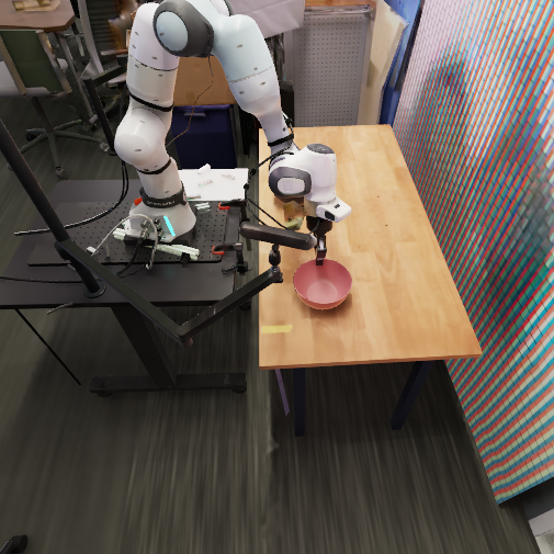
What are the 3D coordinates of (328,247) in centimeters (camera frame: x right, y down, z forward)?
(17.4, -9.9, 136.1)

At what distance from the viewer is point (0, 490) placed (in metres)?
1.622

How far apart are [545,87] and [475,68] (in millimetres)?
444

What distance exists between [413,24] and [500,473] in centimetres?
217.2

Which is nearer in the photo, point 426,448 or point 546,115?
point 546,115

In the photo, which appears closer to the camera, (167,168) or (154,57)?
(154,57)

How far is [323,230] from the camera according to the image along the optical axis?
1.126 m

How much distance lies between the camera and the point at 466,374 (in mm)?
1666

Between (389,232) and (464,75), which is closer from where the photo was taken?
(389,232)

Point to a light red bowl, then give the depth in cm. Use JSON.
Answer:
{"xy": [332, 283], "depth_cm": 124.1}

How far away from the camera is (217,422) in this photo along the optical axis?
5.721 feet

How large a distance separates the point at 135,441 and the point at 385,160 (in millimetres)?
1541

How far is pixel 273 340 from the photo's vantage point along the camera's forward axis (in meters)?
1.135

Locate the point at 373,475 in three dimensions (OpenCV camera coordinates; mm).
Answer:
(377, 770, 1571)

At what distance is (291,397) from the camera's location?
179.8cm

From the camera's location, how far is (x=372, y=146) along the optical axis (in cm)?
174.3

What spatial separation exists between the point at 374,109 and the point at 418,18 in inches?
23.39

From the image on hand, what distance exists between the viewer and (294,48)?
103.23 inches
